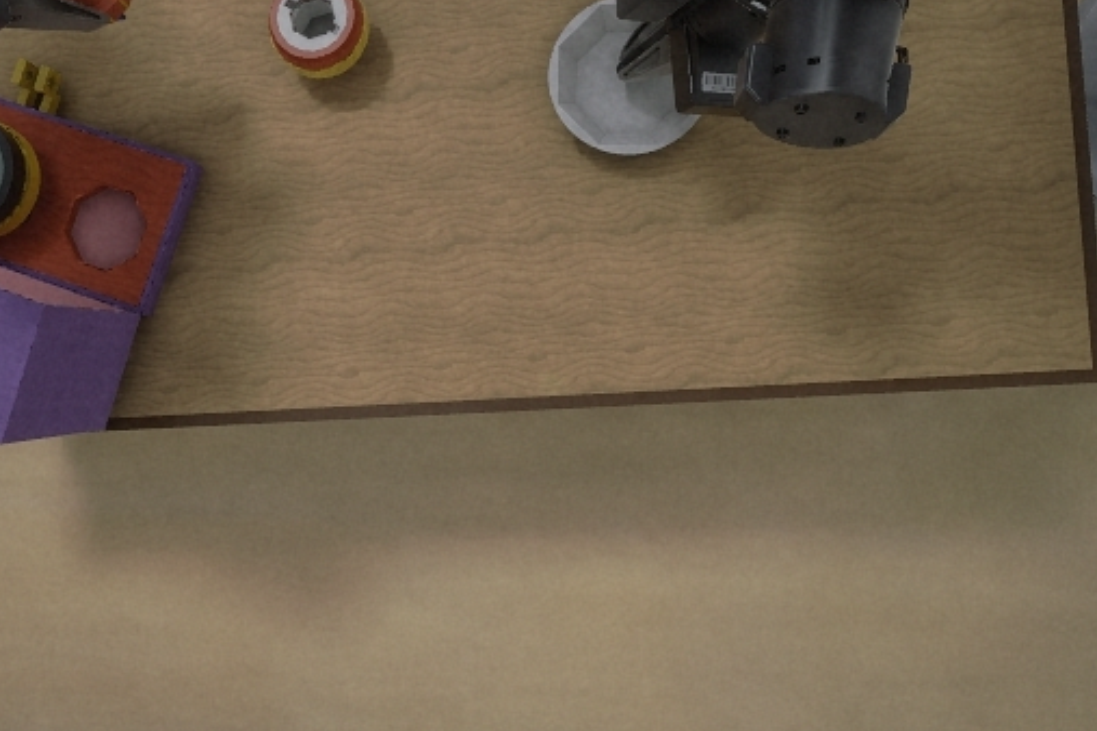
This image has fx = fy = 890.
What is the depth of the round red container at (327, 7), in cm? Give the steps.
Actual size ≈ 6.4 cm
Opposite edges: (268, 25), (369, 25)
Apparent size = 369 - 268 = 101 px
Distance from the camera = focal length · actual size / apparent size = 890 · 6.4 / 101 = 56.4 cm
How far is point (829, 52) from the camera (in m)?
0.37
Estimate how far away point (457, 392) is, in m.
0.59
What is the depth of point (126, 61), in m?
0.63
